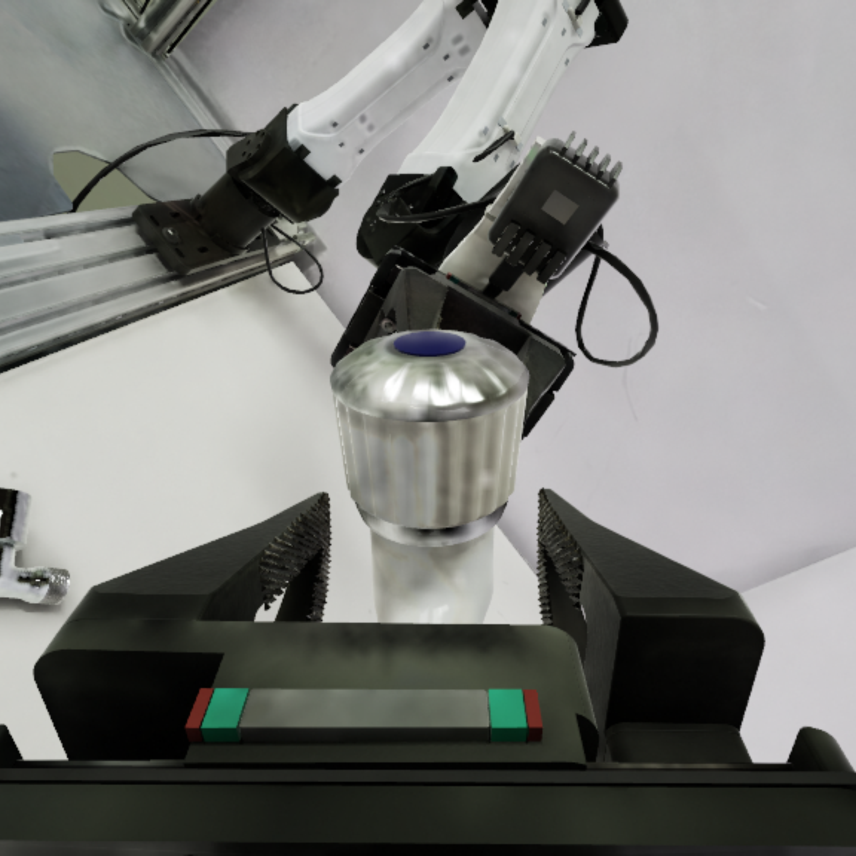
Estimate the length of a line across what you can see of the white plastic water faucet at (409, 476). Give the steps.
Physical size ≈ 3.4 cm
Edge pixels: (345, 476), (515, 476)
Apparent size = 515 − 345 = 170 px
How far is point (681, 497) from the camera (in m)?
0.874
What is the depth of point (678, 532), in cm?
89.7
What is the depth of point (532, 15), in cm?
41.2
